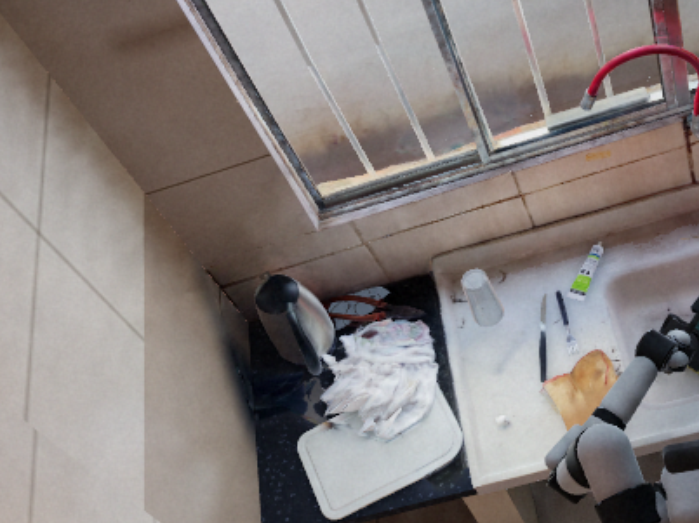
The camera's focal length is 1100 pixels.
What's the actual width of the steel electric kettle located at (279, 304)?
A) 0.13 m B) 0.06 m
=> A) 0.13 m
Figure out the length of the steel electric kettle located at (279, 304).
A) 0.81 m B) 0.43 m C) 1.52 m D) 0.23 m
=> D) 0.23 m
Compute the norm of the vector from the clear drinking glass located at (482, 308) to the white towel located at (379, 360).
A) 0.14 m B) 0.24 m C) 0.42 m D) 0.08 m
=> B) 0.24 m
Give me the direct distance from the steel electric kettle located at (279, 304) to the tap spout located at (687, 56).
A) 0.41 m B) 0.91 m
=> B) 0.91 m
